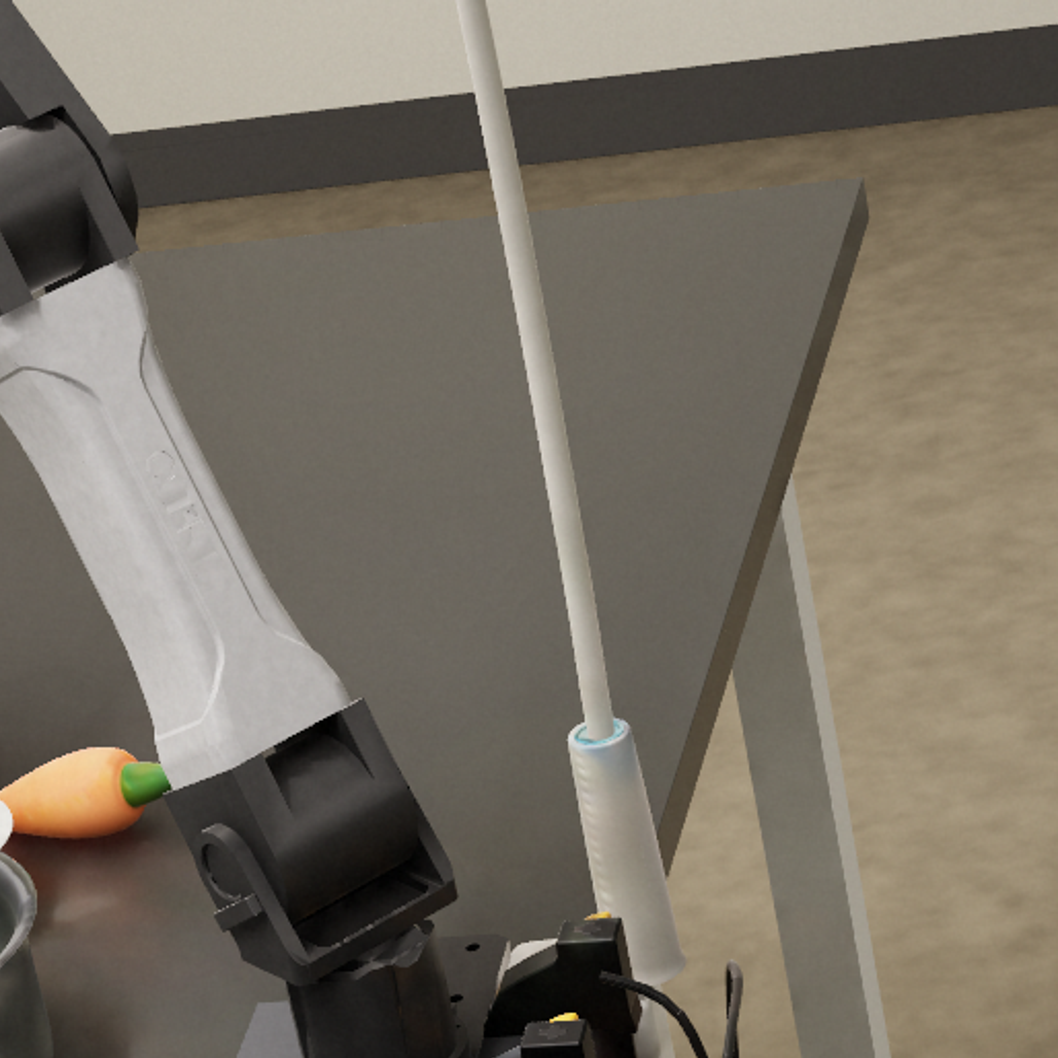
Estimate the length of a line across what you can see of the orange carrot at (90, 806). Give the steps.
Real span ≈ 4.1 cm
Edges: (65, 755), (105, 835)
Span in the image = √((105 − 65)² + (835 − 755)²) = 89 px
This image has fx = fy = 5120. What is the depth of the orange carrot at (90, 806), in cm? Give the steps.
Depth = focal length × real span / span in the image = 5120 × 4.1 / 89 = 235.9 cm
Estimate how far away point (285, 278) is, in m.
2.918
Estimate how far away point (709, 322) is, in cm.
273.9
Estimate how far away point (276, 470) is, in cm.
268.1
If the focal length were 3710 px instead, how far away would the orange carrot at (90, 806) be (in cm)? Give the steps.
Depth = focal length × real span / span in the image = 3710 × 4.1 / 89 = 170.9 cm
